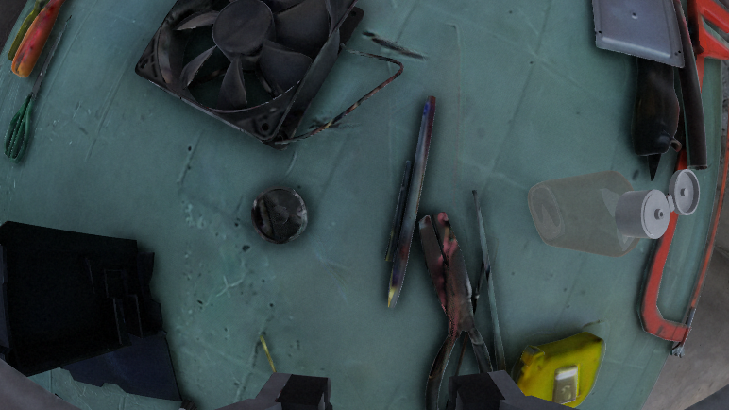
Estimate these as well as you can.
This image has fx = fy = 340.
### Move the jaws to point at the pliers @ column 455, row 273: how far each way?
Right by 4.5 cm and up by 1.0 cm

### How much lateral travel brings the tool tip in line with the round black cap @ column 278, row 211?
Left by 6.9 cm

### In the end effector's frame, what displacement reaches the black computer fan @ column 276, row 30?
Left by 7.2 cm, up by 16.6 cm and forward by 10.7 cm

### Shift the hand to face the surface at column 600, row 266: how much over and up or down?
Right by 17.1 cm and up by 0.3 cm

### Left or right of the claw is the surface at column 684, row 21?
Right

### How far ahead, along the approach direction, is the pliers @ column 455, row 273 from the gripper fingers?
13.3 cm

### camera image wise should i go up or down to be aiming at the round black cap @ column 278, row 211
Up

